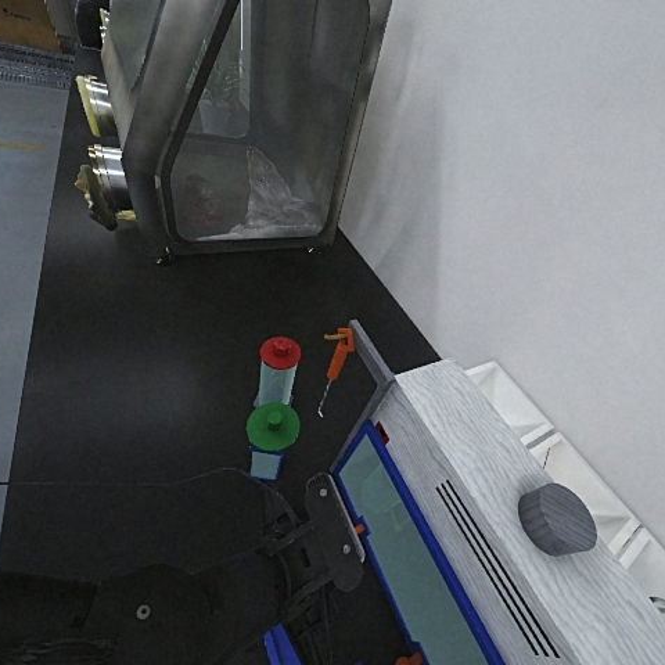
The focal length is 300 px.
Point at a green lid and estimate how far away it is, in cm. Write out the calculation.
Pixel: (280, 426)
Opposite edges: (246, 426), (300, 426)
Apparent size = 300 - 246 = 54 px
Physical size ~ 6.7 cm
Depth = focal length * physical size / apparent size = 300 * 6.7 / 54 = 37.2 cm
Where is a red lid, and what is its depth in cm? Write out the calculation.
Pixel: (283, 358)
Opposite edges: (260, 353), (300, 353)
Apparent size = 300 - 260 = 40 px
Physical size ~ 5.6 cm
Depth = focal length * physical size / apparent size = 300 * 5.6 / 40 = 42.0 cm
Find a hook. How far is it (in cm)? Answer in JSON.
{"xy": [335, 370], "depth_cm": 37.5}
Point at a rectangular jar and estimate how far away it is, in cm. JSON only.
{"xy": [263, 462], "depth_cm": 40.1}
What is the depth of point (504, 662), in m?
0.24
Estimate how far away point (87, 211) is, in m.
0.75
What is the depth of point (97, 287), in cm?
60.3
